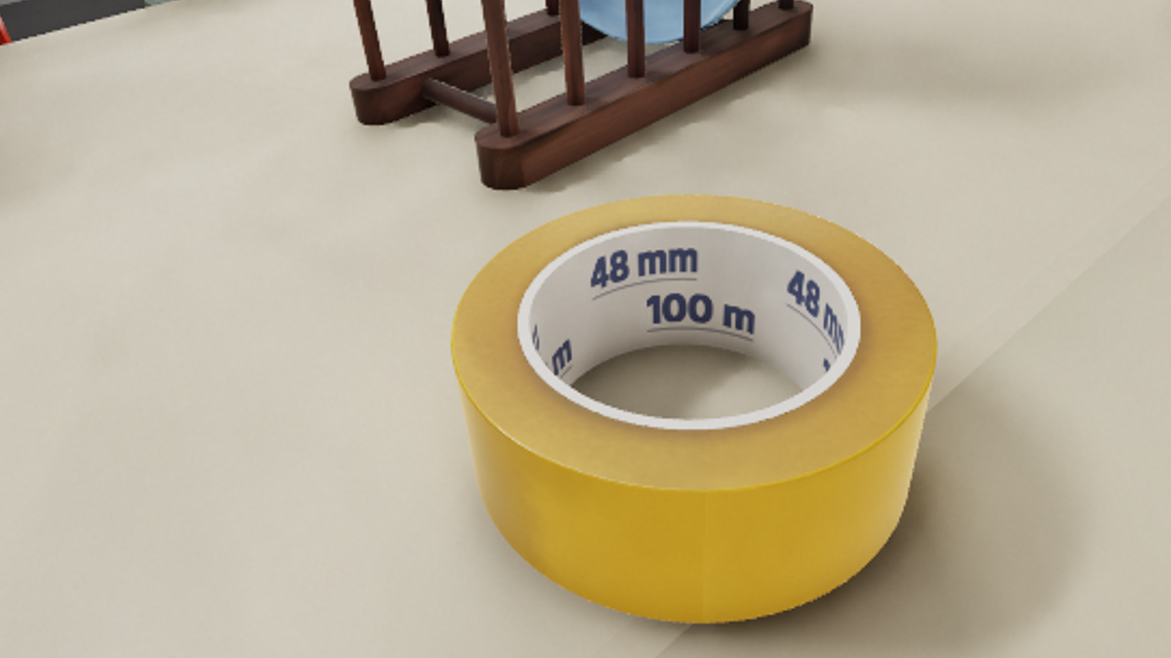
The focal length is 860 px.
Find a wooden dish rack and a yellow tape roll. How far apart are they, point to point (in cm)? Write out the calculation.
Wooden dish rack: at (617, 100), depth ≈ 36.5 cm
Yellow tape roll: at (671, 268), depth ≈ 24.2 cm
Offset in the image plane ≈ 7.3 cm
Depth offset = 36.5 − 24.2 = 12.3 cm
Straight-line distance = √(offset in the image plane² + depth offset²) = √(7.3² + 12.3²) = 14.3 cm
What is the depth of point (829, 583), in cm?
18.3
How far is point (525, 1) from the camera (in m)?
0.554
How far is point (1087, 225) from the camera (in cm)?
29.2
